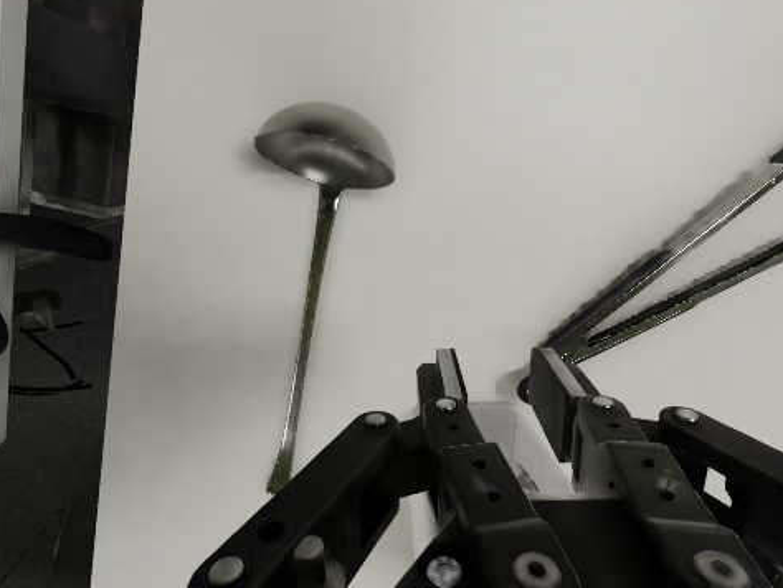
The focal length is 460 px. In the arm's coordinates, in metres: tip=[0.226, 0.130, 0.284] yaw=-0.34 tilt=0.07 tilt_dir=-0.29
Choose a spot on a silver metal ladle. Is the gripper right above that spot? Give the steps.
Silver metal ladle: at (308, 146)
Going straight down, the gripper lands at: (424, 258)
Error right in the image ≈ -0.083 m
Error up in the image ≈ 0.085 m
Image right, in the arm's axes = (cos(yaw), sin(yaw)) = (cos(-0.34), sin(-0.34)) = (0.943, -0.333)
Image up, in the arm's axes = (-sin(yaw), cos(yaw)) = (0.333, 0.943)
Move = error right × image right + error up × image up = -0.083 × (0.943, -0.333) + 0.085 × (0.333, 0.943) = (-0.050, 0.108) m
Goal = tip + move = (0.226, 0.130) + (-0.050, 0.108) = (0.176, 0.238) m
Length of the move = √((-0.050)² + 0.108²) = 0.119 m
Lined up (within 0.02 m)? 0.119 ≥ 0.02, so no
